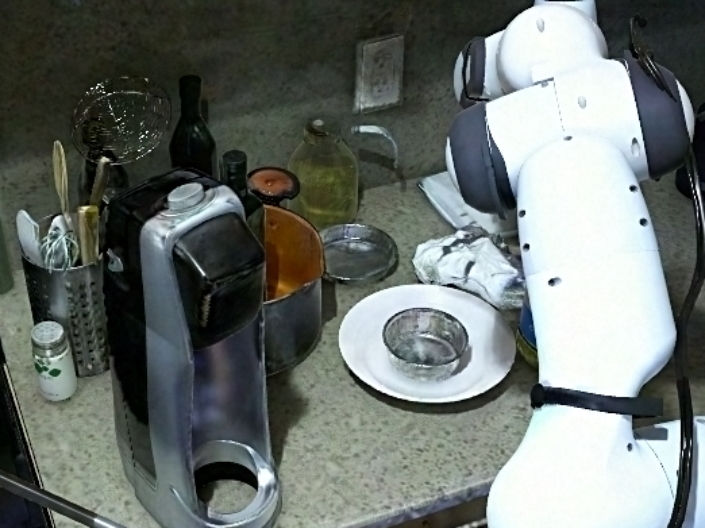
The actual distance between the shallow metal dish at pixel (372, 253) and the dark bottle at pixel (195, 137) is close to 1 ft.
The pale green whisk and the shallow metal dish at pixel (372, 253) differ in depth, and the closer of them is the pale green whisk.
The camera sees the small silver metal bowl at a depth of 5 ft.
